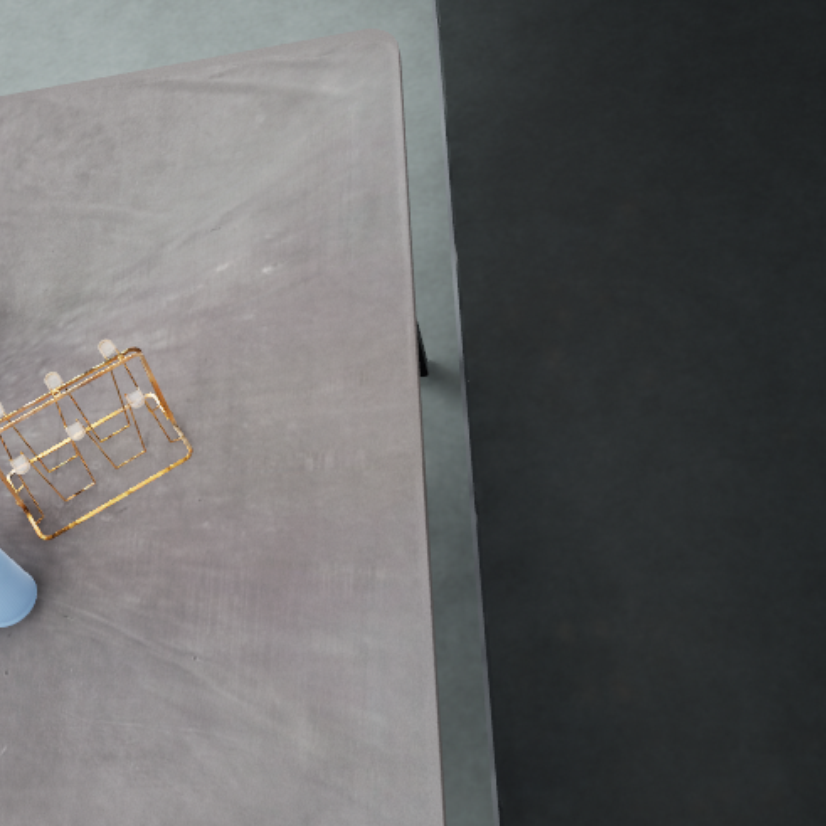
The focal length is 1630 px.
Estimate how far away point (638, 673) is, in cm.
261.7
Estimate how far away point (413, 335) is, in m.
2.142
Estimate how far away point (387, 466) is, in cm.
204.3
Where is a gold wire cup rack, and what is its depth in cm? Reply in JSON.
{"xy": [22, 466], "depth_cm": 200.3}
